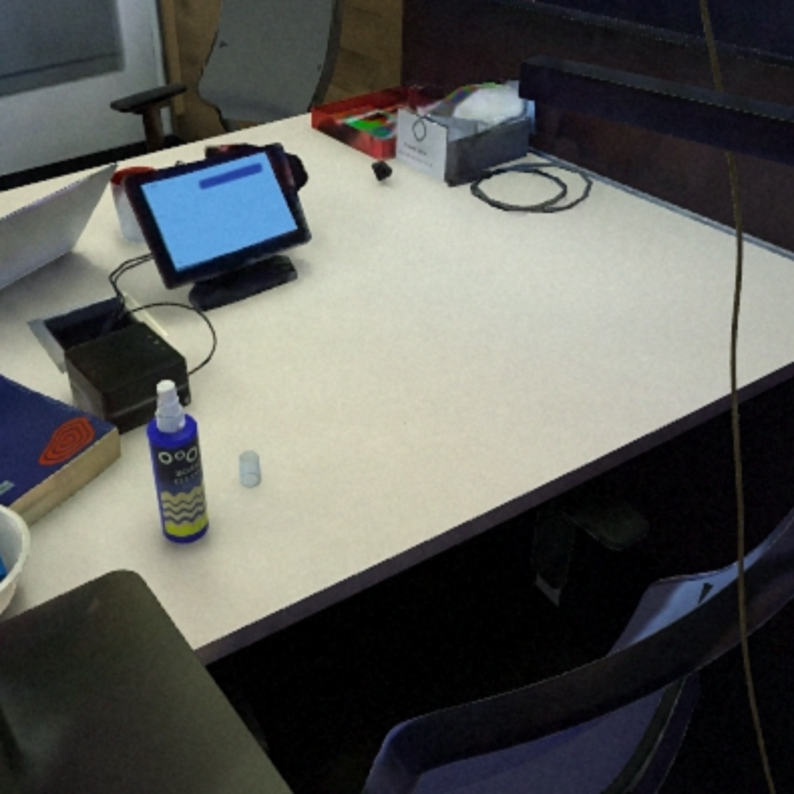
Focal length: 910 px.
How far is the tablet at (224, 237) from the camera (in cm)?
136.8
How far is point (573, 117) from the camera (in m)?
1.71
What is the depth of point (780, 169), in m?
1.39
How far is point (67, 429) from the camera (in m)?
1.06
